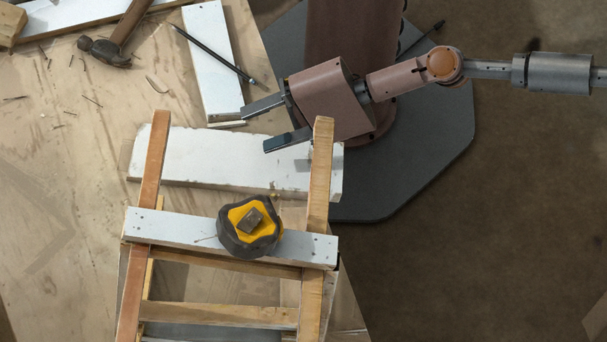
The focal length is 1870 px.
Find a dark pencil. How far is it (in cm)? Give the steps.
Pixel: (234, 67)
Edges: (165, 21), (257, 85)
Size in the image = sqrt((257 - 165)^2 + (85 - 21)^2) = 112 px
Actual size: about 18.6 cm
Distance from the camera = focal length * actual size / size in the image = 1870 * 18.6 / 112 = 310.6 cm
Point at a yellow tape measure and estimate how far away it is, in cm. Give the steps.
Pixel: (239, 230)
Edges: (217, 231), (282, 223)
Size in the image = sqrt((282 - 217)^2 + (231 - 223)^2) = 65 px
Actual size: about 8.7 cm
Distance from the camera = focal length * actual size / size in the image = 1870 * 8.7 / 65 = 250.3 cm
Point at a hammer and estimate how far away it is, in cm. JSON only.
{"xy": [122, 32], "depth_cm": 295.6}
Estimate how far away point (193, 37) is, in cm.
295.9
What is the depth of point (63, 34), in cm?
298.2
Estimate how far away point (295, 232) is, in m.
2.50
